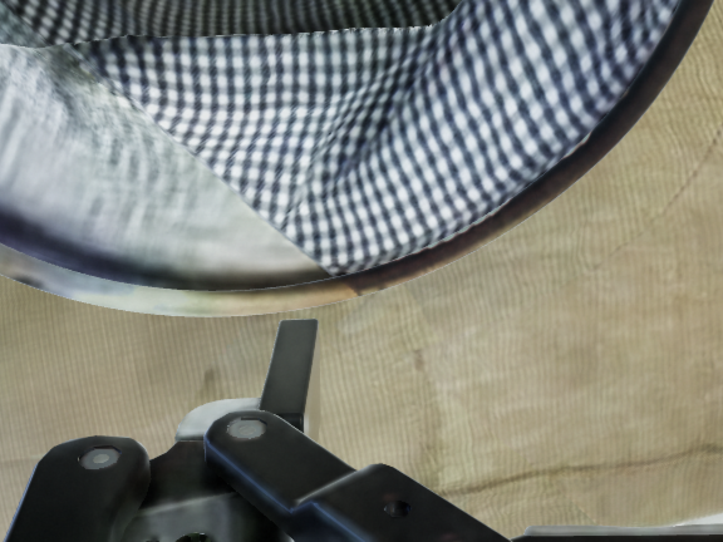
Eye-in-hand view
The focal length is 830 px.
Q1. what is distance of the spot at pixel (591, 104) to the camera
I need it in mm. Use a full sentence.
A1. Along the camera's viewing axis, the spot at pixel (591, 104) is 281 mm out.

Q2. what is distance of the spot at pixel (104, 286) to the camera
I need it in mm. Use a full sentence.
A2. Along the camera's viewing axis, the spot at pixel (104, 286) is 312 mm out.

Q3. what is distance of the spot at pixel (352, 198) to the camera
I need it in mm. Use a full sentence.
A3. Along the camera's viewing axis, the spot at pixel (352, 198) is 329 mm out.

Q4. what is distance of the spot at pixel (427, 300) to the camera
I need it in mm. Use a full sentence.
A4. Along the camera's viewing axis, the spot at pixel (427, 300) is 462 mm out.

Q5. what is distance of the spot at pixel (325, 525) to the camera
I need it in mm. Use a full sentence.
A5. Along the camera's viewing axis, the spot at pixel (325, 525) is 92 mm out.

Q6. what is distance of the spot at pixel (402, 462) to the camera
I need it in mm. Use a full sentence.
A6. Along the camera's viewing axis, the spot at pixel (402, 462) is 481 mm out.

